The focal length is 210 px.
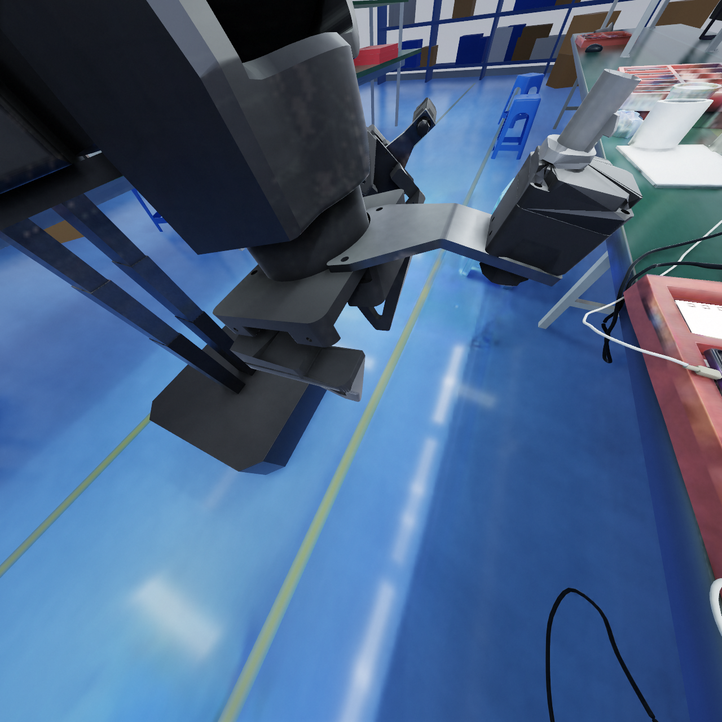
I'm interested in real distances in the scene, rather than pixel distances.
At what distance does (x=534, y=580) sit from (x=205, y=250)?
1.20 meters

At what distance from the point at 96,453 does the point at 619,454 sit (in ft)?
7.95

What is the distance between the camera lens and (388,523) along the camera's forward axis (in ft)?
2.68

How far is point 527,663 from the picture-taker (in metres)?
0.62

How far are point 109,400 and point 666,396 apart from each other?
2059mm

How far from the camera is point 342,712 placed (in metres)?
0.60

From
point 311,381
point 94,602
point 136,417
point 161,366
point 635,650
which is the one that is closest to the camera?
point 311,381

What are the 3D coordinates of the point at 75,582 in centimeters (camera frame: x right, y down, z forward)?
(-108.4, 84.4, 79.2)

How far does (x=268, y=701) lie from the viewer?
619 millimetres

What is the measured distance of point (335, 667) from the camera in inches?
25.29

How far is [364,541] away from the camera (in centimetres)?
79.4

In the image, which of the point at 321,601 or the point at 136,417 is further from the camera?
the point at 136,417

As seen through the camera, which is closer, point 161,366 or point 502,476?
point 502,476

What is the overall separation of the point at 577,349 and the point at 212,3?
165.5cm

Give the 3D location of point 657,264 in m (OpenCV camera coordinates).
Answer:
(0.499, -0.162, 0.351)

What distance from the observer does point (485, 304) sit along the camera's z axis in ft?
4.50

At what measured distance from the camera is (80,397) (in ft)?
4.02
